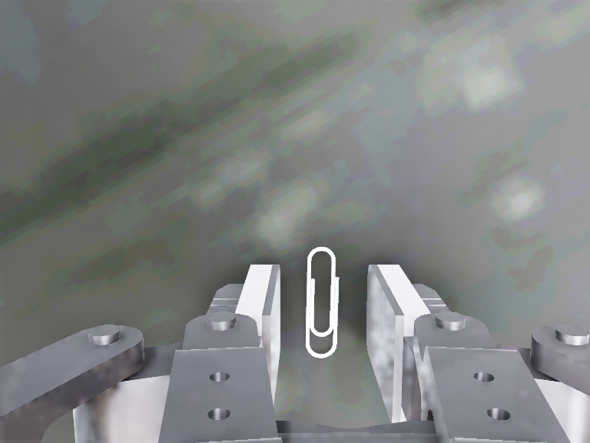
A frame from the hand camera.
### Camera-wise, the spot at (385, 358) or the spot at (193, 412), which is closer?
The spot at (193, 412)

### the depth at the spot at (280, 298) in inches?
Approx. 6.0 inches

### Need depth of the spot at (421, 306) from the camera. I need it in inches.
Approx. 4.7 inches

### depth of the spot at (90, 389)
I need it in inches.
Approx. 3.6 inches

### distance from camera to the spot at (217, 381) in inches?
Approx. 3.1 inches

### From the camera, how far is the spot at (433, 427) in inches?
Approx. 3.1 inches

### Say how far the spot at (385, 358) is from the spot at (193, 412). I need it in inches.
Approx. 2.6 inches

